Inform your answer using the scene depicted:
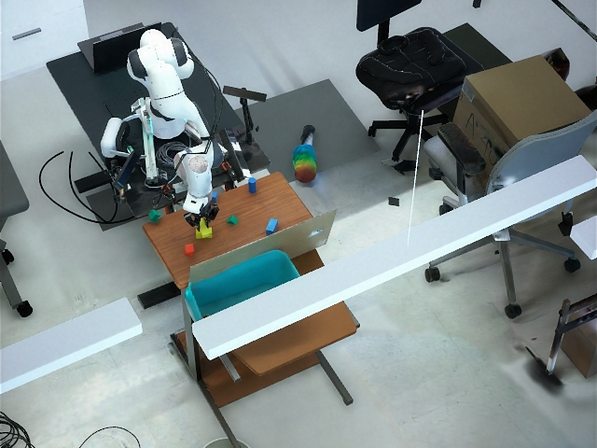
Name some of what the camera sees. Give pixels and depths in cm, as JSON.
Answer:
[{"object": "panel", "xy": [288, 240], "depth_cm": 455.8}]

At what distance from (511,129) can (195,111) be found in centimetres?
127.5

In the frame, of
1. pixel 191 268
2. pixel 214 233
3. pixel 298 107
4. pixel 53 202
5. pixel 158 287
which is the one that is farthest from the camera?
pixel 298 107

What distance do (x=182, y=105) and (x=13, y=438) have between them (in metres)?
1.527

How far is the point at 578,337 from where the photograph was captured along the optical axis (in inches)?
198.27

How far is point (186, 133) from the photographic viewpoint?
5.038 meters

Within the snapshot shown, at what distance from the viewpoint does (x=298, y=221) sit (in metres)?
4.691

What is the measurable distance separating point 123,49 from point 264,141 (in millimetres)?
1031

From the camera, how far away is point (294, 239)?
15.015 ft

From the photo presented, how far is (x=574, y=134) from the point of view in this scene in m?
4.584

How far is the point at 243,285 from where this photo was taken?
15.108 ft

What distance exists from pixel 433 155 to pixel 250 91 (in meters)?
0.902

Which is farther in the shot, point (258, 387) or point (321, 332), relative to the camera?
point (258, 387)

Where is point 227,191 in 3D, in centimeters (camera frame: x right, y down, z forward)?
(-28.0, -12.6, 479.0)

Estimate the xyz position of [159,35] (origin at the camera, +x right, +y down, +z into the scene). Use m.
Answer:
(-0.507, -0.691, 4.465)

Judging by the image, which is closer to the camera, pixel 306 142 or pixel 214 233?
pixel 214 233

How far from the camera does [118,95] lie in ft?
17.017

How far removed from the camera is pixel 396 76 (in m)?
5.507
